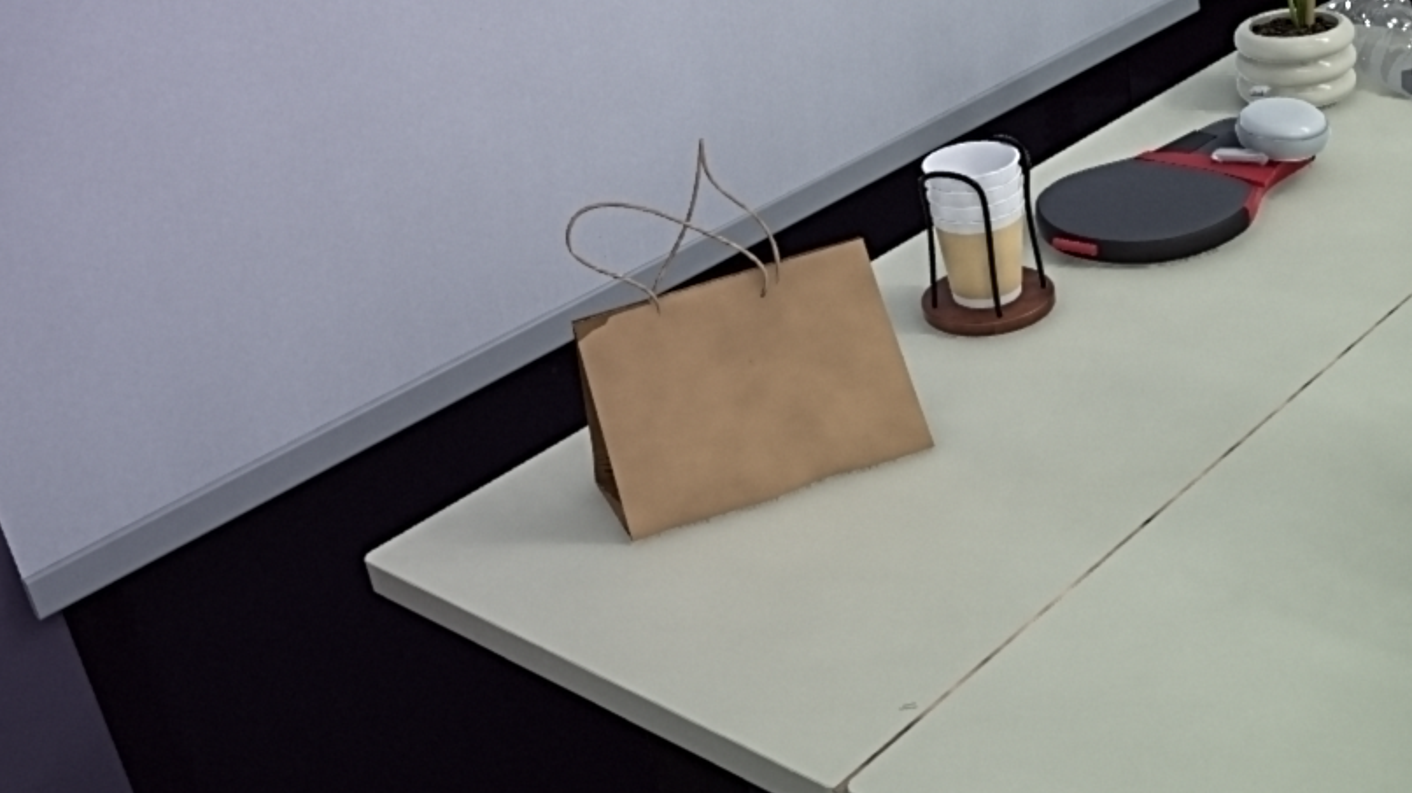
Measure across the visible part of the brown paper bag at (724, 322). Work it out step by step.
Real size ~ 20.1 cm
Endpoints: (580, 369), (873, 274)
Size in the image = sqrt((873 - 580)**2 + (369 - 274)**2) = 308 px
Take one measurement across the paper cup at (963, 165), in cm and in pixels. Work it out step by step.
Real size ~ 7.4 cm
Endpoints: (921, 165), (1016, 165)
Size in the image = 1016 - 921 = 95 px
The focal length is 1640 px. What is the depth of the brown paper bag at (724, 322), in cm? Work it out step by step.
Depth = focal length * real size / size in the image = 1640 * 20.1 / 308 = 107.0 cm
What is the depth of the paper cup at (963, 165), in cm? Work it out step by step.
Depth = focal length * real size / size in the image = 1640 * 7.4 / 95 = 127.7 cm
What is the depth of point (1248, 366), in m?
1.143
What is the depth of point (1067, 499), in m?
1.023
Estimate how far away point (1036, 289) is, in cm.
127.3
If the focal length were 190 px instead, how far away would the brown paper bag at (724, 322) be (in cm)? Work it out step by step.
Depth = focal length * real size / size in the image = 190 * 20.1 / 308 = 12.4 cm
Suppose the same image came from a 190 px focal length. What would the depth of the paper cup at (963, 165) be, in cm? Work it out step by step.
Depth = focal length * real size / size in the image = 190 * 7.4 / 95 = 14.8 cm
